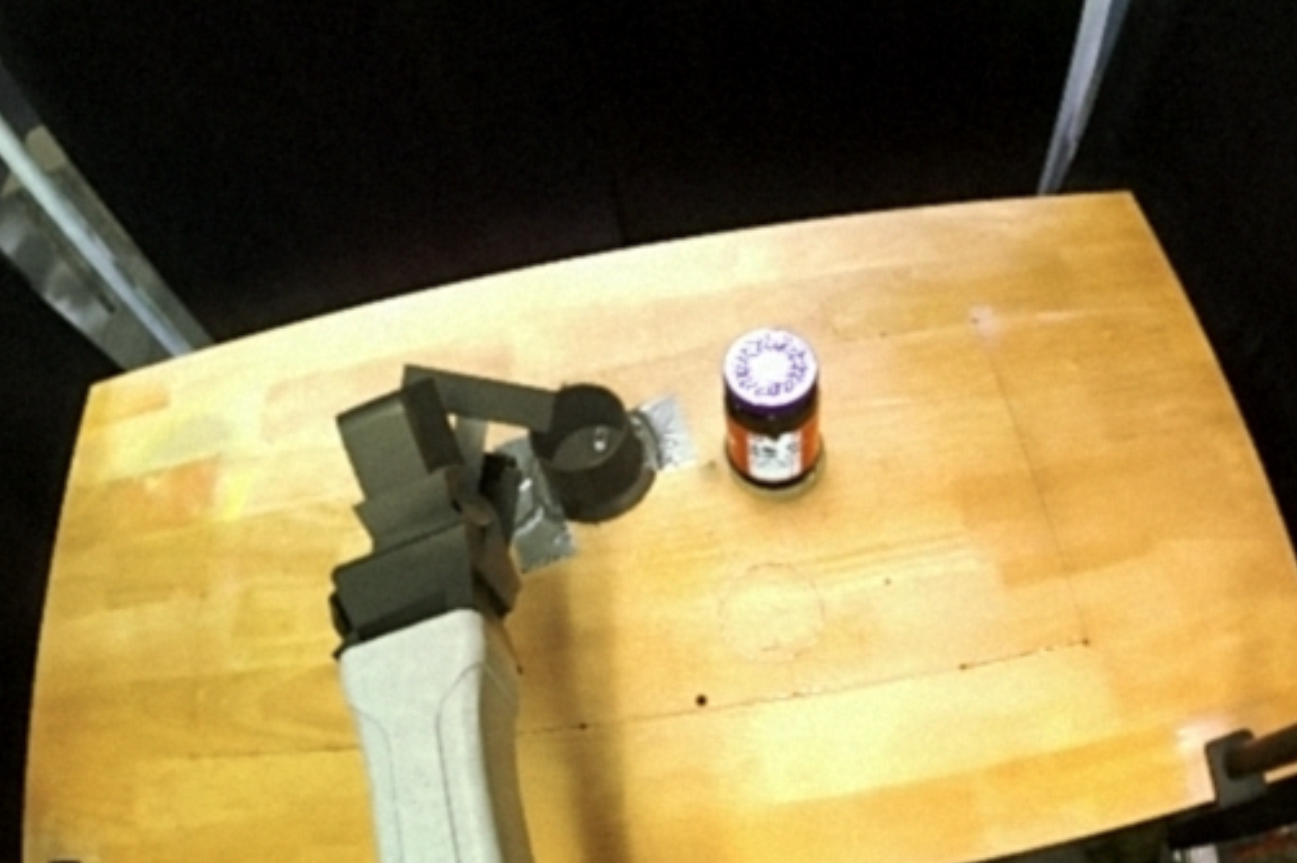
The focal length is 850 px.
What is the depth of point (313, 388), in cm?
78.8
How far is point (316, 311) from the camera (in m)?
1.21
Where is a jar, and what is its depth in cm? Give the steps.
Pixel: (758, 437)
Opposite edges: (729, 439), (818, 434)
Apparent size = √((818 − 729)² + (439 − 434)²) = 89 px
Physical size ≈ 6.6 cm
Distance = focal length × physical size ÷ apparent size = 850 × 6.6 ÷ 89 = 63.0 cm
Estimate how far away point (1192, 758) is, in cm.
54.9
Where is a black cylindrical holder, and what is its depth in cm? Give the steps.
Pixel: (582, 471)
Opposite edges: (545, 474), (632, 431)
Apparent size = √((632 − 545)² + (474 − 431)²) = 97 px
Physical size ≈ 7.5 cm
Distance = focal length × physical size ÷ apparent size = 850 × 7.5 ÷ 97 = 65.7 cm
